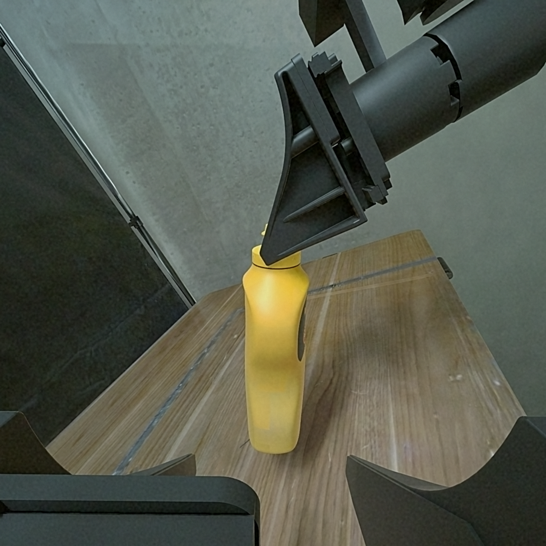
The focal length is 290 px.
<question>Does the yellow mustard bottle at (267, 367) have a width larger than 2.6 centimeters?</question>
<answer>yep</answer>
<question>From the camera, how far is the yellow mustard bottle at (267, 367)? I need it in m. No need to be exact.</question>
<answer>0.22 meters</answer>
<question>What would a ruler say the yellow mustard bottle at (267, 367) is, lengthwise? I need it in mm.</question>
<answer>160 millimeters</answer>
